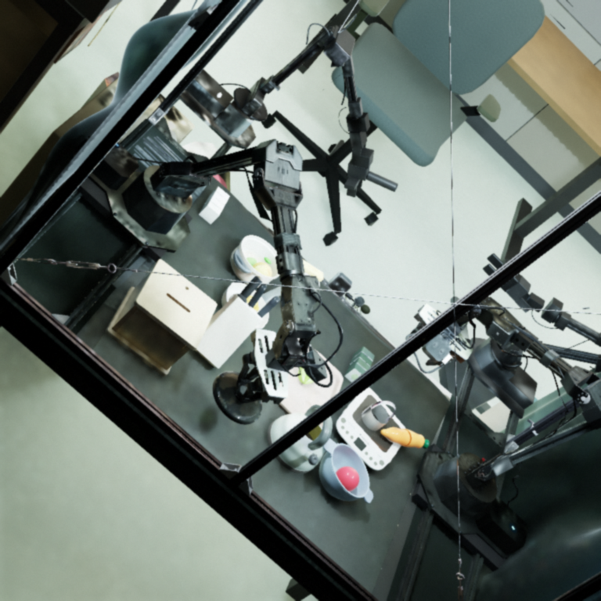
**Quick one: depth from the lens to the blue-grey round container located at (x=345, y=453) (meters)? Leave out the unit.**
2.40

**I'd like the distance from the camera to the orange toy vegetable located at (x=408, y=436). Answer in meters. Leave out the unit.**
2.53

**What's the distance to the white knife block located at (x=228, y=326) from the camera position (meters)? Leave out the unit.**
2.31

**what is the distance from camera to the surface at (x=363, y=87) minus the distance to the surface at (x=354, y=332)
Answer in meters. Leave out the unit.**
1.19

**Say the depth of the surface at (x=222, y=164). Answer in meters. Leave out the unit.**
2.24

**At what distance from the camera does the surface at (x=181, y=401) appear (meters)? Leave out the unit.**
2.23

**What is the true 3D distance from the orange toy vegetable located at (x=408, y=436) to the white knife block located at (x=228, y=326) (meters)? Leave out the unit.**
0.51

